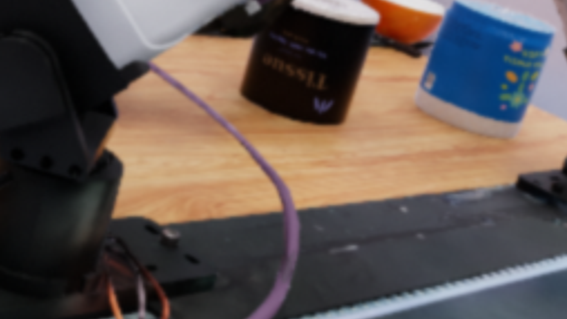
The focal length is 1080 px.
If I'm looking through this camera, how far away is the surface at (338, 68) in cm? Leave out the unit.
93.1

If I'm looking through this camera, how far away is the surface at (222, 264) in cm? Leave out the unit.
62.2

If I'm looking through this camera, how far away is the paper towel roll at (298, 47) in cm? Leave out the unit.
92.1

